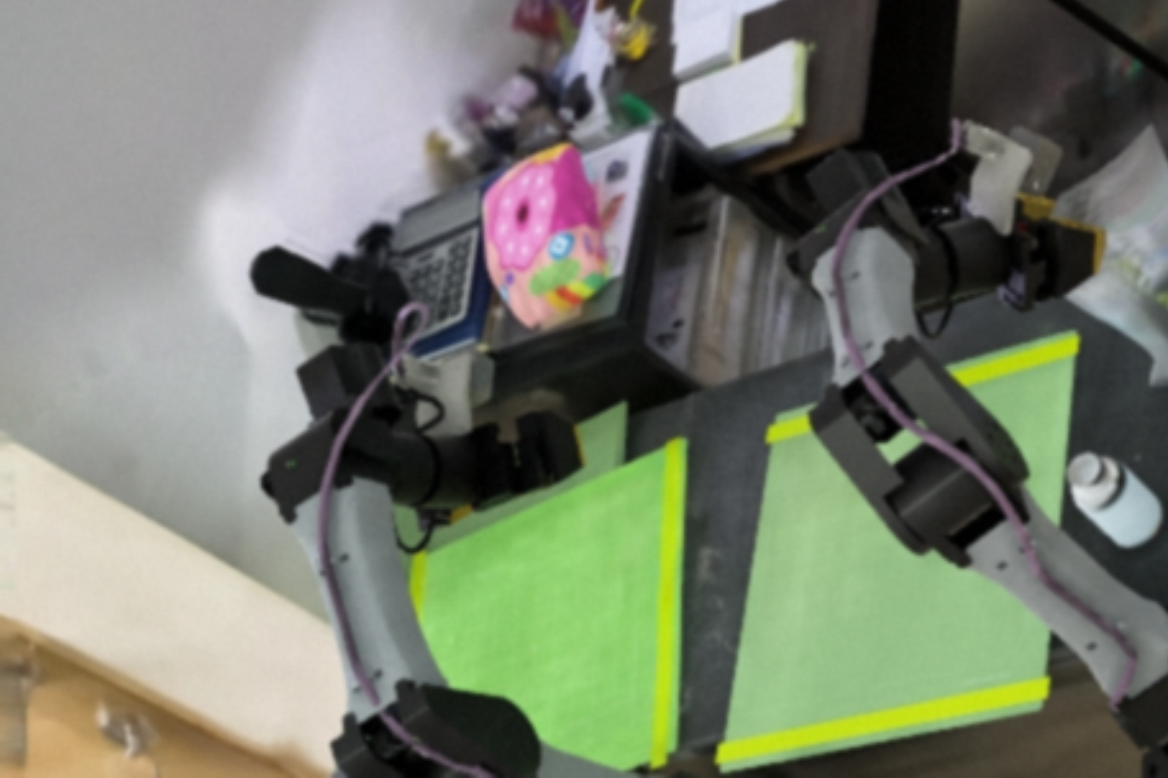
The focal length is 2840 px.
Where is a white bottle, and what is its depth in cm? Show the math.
Pixel: (1120, 502)
Edges: (1073, 458), (1152, 537)
Apparent span = sqrt((1152 - 1073)^2 + (537 - 458)^2) = 112 px
Real span: about 9.4 cm
Depth = focal length * real span / apparent span = 2840 * 9.4 / 112 = 238.4 cm
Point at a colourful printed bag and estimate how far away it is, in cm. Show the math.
Pixel: (521, 216)
Edges: (486, 260), (598, 220)
Apparent span = sqrt((598 - 486)^2 + (260 - 220)^2) = 119 px
Real span: about 12.8 cm
Depth = focal length * real span / apparent span = 2840 * 12.8 / 119 = 305.5 cm
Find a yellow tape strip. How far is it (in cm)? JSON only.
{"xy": [872, 725], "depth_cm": 237.4}
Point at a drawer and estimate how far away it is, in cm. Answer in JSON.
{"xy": [733, 321], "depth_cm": 296.0}
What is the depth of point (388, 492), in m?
2.130
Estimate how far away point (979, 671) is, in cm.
233.2
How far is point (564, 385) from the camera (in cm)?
288.2
